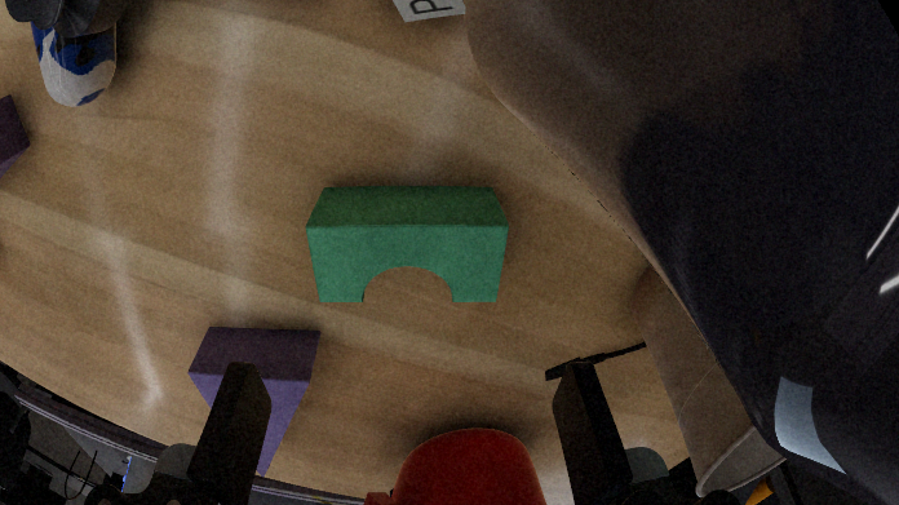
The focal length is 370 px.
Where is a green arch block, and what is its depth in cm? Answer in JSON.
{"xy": [392, 237], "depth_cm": 13.2}
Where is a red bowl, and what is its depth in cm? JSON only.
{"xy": [479, 486], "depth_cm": 22.7}
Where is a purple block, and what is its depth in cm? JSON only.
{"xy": [22, 145], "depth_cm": 11.2}
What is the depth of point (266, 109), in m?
0.132
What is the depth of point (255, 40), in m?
0.113
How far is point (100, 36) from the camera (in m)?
0.082
